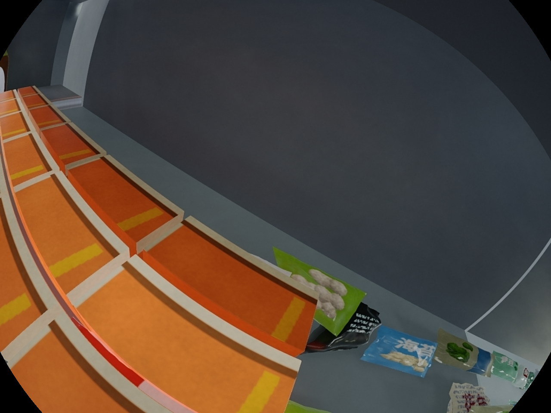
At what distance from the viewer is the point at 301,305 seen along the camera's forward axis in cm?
12.8

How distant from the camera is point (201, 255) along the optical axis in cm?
12.9

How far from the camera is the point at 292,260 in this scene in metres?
0.191

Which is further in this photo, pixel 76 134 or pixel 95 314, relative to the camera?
pixel 76 134

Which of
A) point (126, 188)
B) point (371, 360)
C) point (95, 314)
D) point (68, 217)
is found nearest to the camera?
point (95, 314)

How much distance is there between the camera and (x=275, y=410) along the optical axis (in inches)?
2.63

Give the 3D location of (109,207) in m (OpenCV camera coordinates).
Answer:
(-0.118, 0.001, 0.120)

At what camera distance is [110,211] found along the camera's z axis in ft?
0.388

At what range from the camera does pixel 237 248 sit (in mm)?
149

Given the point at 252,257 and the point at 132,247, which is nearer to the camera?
the point at 132,247

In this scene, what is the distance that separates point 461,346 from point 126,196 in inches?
17.86

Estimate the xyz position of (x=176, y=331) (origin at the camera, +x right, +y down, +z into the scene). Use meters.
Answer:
(-0.047, 0.060, 0.083)

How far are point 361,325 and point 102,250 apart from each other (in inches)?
8.79

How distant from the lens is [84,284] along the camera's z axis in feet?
0.247

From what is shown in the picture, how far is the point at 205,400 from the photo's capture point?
0.200ft

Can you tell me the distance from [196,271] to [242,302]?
33 millimetres

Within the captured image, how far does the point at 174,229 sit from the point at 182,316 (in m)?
0.064

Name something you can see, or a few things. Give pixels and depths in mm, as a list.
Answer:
- orange box (136, 322): 76 mm
